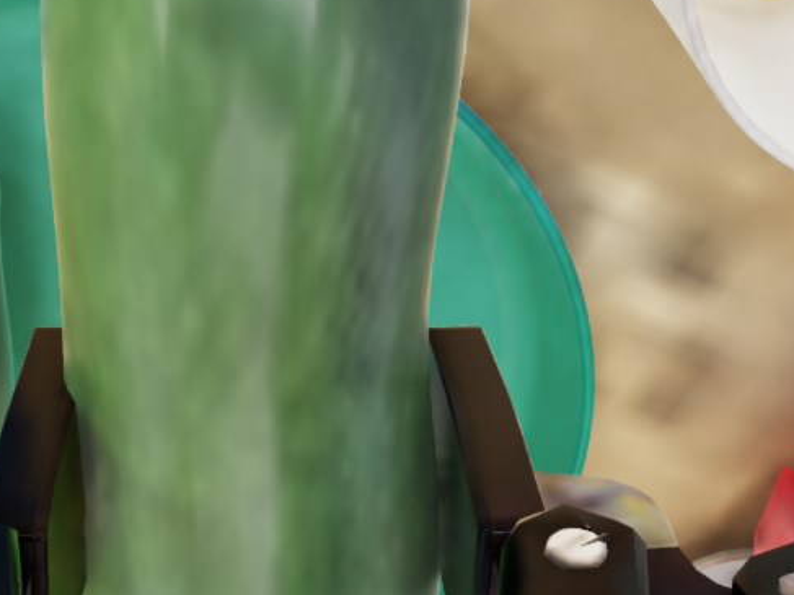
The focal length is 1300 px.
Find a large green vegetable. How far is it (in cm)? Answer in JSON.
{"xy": [193, 230], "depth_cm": 11.6}
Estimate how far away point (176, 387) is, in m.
0.12
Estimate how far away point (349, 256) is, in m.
0.12
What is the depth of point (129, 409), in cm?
12.8
